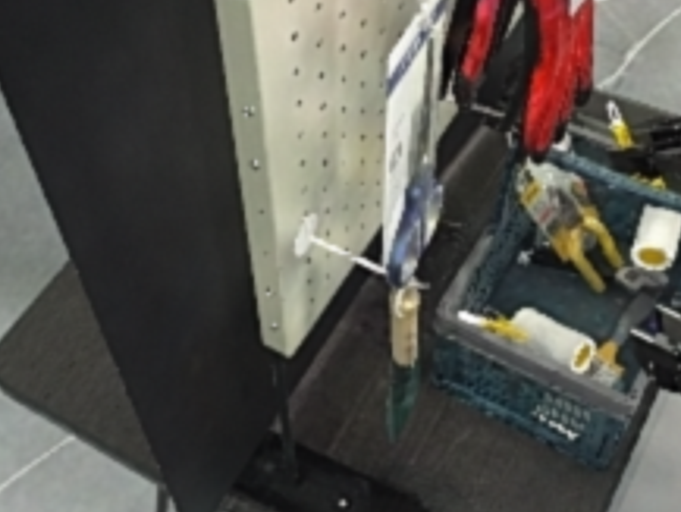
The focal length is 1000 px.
**Question:** Straight-line distance, the garden trowel located at x=403, y=353 to the yellow handled pliers located at x=575, y=215? [mm]
**Answer:** 414mm

**Question:** Distance to the point at x=500, y=501 exceeds distance to the point at x=522, y=92 by how much? [mm]
**Answer:** 313mm

**Question:** Who's closer to the camera, the point at x=86, y=331 or the blue handled scissors located at x=415, y=111?
**Answer:** the blue handled scissors located at x=415, y=111

**Question:** What's the length of the vector from the point at x=641, y=149 to the blue shopping basket located at x=503, y=271? [mm]
**Answer:** 253mm

**Question:** how far is the point at x=86, y=331 from the blue handled scissors located at x=415, y=111 in real life
[mm]
**Answer:** 704mm

**Question:** Estimate depth: the blue shopping basket located at x=503, y=271. [mm]
**Answer:** 1209mm

